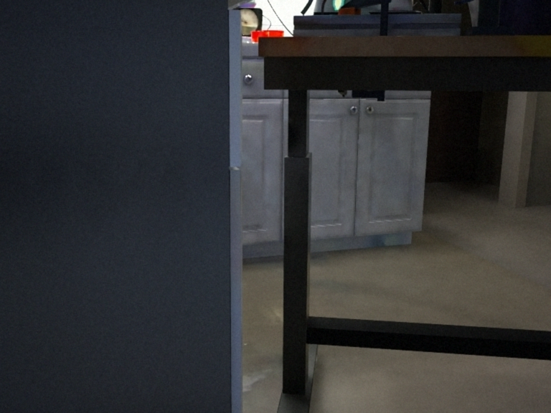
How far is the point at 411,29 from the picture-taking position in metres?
0.953

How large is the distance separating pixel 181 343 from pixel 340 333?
2.457 ft

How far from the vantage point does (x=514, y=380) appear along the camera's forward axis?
1.565 meters

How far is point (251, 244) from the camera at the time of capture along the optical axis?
248.0cm

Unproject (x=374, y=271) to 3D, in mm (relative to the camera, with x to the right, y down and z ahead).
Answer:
(414, 270, 2426)

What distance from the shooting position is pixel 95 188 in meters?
0.554

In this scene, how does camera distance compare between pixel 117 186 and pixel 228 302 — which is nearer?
pixel 117 186

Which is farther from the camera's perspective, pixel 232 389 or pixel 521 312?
pixel 521 312

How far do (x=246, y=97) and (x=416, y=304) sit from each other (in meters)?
1.035

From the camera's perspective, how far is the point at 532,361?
1.669 m

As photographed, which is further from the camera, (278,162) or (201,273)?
(278,162)

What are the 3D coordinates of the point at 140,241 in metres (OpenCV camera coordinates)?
(-0.134, 0.035, 0.578)

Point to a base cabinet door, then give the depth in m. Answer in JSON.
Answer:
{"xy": [375, 125], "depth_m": 2.543}

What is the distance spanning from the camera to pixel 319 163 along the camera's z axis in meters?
2.495

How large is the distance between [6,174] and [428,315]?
1697 mm

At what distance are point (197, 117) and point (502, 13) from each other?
0.671 metres

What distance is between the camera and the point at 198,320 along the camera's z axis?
61.5 cm

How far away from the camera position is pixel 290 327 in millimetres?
1314
